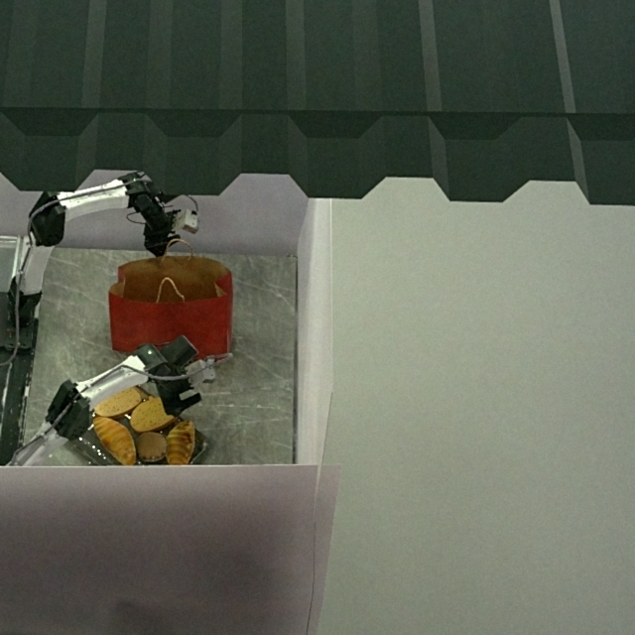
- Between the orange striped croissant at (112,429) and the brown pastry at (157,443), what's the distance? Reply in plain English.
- The distance from the orange striped croissant at (112,429) to the brown pastry at (157,443) is 0.13 m.
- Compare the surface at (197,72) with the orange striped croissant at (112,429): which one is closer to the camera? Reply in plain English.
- Of the surface at (197,72) and the orange striped croissant at (112,429), the lower depth value goes to the surface at (197,72).
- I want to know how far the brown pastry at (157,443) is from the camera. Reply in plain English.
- The depth of the brown pastry at (157,443) is 4.22 m.
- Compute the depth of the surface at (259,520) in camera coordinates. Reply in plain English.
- The surface at (259,520) appears at a camera distance of 3.47 m.
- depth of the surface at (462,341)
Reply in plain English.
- From the viewpoint of this photo, the surface at (462,341) is 5.45 m away.
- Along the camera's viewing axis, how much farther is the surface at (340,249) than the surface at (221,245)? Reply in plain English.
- The distance from the camera to the surface at (340,249) exceeds that to the surface at (221,245) by 0.93 m.
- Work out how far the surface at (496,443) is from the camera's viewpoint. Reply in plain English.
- The distance from the camera to the surface at (496,443) is 5.24 m.
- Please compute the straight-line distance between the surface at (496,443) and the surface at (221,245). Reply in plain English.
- Measured in 3D, the distance from the surface at (496,443) to the surface at (221,245) is 1.18 m.
